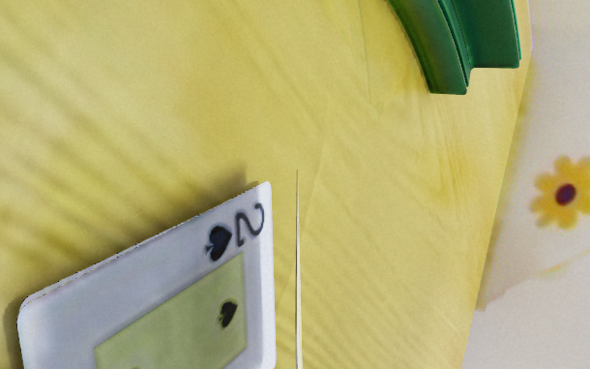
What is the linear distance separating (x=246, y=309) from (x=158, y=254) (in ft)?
0.150

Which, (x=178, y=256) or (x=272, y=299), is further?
(x=272, y=299)

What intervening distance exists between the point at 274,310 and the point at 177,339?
4.7 cm

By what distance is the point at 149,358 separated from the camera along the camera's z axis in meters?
0.145

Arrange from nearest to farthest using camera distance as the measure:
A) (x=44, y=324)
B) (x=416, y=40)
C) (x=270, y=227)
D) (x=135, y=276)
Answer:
(x=44, y=324), (x=135, y=276), (x=270, y=227), (x=416, y=40)

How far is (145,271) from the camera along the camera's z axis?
140 millimetres

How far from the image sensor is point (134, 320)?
5.48 inches

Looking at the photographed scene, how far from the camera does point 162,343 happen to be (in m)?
0.149

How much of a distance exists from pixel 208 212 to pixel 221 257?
1.5cm

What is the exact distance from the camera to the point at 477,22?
280 mm

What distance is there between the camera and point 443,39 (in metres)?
0.273

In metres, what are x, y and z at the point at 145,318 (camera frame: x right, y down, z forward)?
(-0.034, 0.030, 0.142)

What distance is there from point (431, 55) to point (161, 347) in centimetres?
19.4

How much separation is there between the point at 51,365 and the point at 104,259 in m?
0.023

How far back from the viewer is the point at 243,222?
17.3cm

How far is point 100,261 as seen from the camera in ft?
0.428

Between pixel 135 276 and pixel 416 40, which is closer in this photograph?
pixel 135 276

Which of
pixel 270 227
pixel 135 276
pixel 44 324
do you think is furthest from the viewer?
pixel 270 227

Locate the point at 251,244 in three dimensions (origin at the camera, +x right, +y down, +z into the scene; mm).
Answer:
(-12, 17, 179)

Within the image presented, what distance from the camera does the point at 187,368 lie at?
15.9 cm

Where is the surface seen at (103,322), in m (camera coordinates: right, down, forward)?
(-0.039, 0.028, 0.131)

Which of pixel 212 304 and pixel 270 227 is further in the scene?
pixel 270 227

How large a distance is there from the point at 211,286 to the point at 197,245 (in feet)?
0.045
